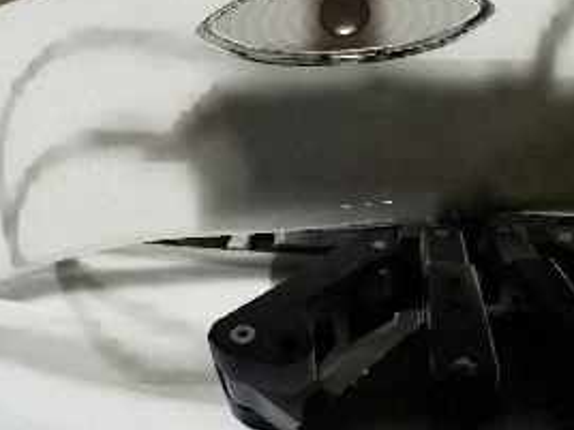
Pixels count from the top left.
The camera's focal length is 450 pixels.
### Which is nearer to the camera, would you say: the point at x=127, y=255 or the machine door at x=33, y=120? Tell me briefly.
Closer: the machine door at x=33, y=120

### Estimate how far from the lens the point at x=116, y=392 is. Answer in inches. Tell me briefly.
Estimated at 6.5 inches.

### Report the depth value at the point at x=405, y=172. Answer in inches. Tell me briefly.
5.0 inches from the camera.

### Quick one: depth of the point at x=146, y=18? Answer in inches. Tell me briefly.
Roughly 5.9 inches from the viewpoint.

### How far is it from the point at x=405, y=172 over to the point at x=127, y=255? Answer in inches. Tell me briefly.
Approximately 4.7 inches.

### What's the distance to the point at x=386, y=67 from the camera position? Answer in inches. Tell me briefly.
Depth: 5.2 inches.

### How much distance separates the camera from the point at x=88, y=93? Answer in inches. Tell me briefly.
5.9 inches.

